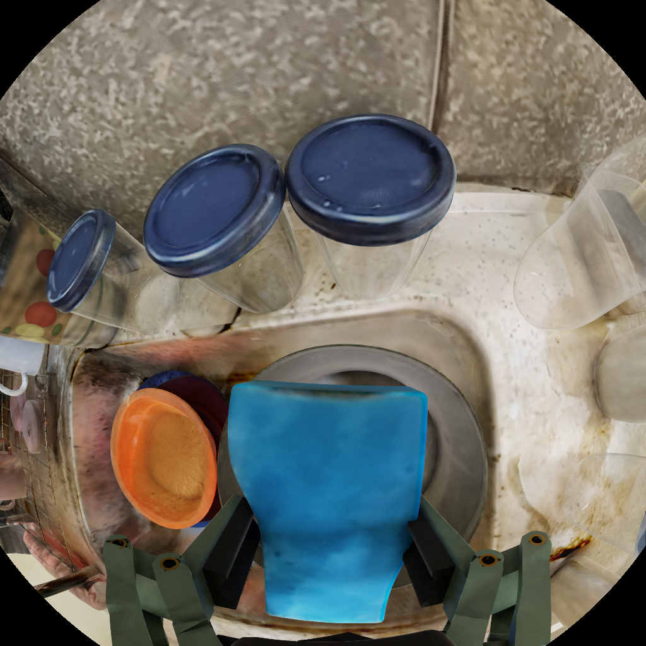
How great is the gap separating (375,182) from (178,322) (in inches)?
8.14

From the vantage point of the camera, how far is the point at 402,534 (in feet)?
0.26

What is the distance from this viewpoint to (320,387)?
102 mm

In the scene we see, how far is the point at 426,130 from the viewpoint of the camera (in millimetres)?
108

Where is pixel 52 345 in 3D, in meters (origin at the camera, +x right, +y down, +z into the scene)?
(-0.406, 0.034, 0.258)

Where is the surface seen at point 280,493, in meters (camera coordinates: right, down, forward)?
(-0.016, 0.064, 0.086)

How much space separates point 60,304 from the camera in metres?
0.12

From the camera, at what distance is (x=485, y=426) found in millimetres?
172

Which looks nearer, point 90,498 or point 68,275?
point 68,275

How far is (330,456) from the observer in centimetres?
8.7

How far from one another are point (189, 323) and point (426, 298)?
203 millimetres

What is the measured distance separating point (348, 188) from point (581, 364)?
24.3 centimetres

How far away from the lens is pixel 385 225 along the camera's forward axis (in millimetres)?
99

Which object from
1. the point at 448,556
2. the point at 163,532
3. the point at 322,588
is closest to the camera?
the point at 448,556

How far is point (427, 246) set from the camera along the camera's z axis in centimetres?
21.0

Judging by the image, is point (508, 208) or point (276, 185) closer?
point (276, 185)

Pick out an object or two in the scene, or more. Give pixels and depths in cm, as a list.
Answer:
- blue sponge (367,470): 8.5 cm
- orange container (149,421): 28.6 cm
- clear jar (137,294): 17.5 cm

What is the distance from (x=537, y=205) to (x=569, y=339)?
138mm
